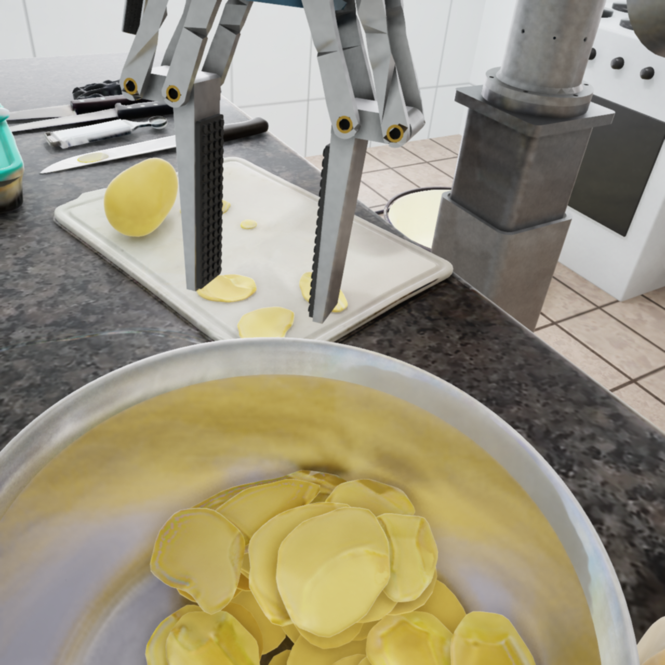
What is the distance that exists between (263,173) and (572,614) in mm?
669

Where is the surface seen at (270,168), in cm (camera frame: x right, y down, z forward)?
(-8.3, -22.0, 85.0)

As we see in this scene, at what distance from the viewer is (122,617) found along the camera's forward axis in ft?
1.136

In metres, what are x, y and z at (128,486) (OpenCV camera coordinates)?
(-0.109, 0.082, 0.340)

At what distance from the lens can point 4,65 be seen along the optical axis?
1.118 metres

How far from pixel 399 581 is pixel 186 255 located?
7.40 inches

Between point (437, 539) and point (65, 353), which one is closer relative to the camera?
point (437, 539)

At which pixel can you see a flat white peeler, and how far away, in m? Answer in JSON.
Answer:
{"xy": [120, 128], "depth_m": 0.880}

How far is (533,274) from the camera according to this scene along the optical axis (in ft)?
2.989

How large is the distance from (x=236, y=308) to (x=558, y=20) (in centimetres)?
49.5

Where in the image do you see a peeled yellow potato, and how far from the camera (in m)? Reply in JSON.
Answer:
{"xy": [150, 200], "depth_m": 0.632}

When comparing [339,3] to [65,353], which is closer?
[339,3]

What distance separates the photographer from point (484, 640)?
0.299 m

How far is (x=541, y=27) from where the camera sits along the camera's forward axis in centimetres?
72.5

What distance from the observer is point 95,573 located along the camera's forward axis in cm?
34.3

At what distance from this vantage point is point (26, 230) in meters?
0.673

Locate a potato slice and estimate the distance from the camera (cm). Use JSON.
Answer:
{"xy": [233, 289], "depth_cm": 59.4}

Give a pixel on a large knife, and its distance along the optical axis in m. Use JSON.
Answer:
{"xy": [148, 145], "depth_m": 0.863}

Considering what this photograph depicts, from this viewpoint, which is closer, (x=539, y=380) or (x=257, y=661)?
(x=257, y=661)

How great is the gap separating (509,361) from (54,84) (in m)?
0.908

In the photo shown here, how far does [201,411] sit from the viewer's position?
345mm
